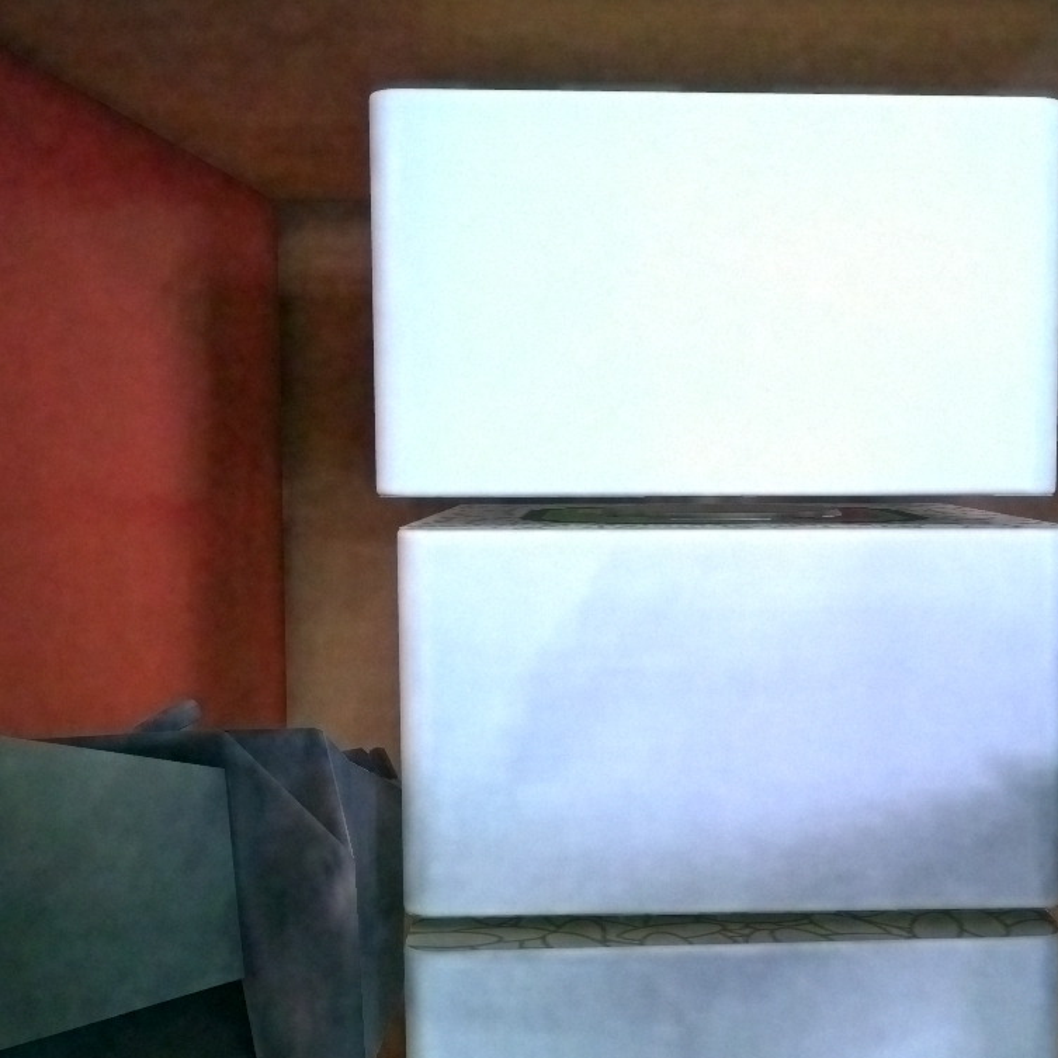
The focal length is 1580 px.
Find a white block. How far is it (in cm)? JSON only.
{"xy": [548, 690], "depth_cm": 8.5}
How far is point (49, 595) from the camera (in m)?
0.103
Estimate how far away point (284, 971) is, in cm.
7.4
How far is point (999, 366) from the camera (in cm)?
8.5
